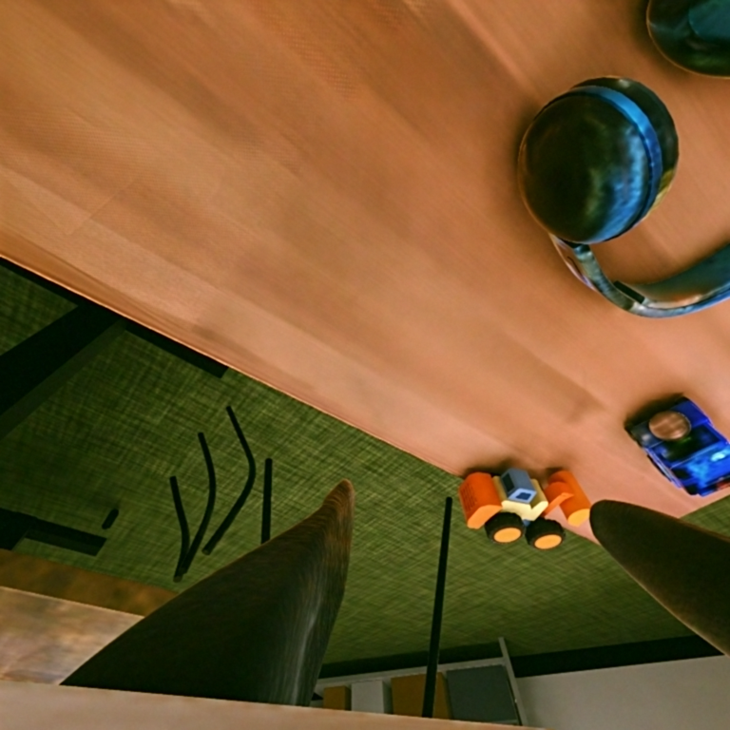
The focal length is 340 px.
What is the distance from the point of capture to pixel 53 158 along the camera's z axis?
17.4 cm

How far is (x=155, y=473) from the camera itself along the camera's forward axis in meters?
1.036

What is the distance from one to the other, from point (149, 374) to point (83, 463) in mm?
446

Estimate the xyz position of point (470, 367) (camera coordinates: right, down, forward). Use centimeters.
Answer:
(8.1, 0.2, 25.9)

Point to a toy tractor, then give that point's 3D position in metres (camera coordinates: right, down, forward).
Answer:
(521, 511), at (0.140, 0.131, 0.304)

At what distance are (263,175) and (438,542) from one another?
1429 millimetres

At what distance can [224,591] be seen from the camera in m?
0.048

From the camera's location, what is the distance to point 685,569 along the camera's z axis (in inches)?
3.47

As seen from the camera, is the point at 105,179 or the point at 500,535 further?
the point at 500,535

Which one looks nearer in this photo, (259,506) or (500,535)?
(500,535)

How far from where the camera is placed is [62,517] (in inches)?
45.48

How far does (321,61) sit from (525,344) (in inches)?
8.14

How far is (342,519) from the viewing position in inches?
3.76

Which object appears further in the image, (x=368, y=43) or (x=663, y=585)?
(x=368, y=43)

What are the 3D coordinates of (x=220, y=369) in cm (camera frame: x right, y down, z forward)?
(-28.6, 0.8, 67.6)

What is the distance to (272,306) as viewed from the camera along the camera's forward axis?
22.6 cm

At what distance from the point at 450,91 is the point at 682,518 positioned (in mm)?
1744

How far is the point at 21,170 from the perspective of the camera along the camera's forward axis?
177 millimetres

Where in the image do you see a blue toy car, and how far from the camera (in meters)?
[695,461], 0.250 meters
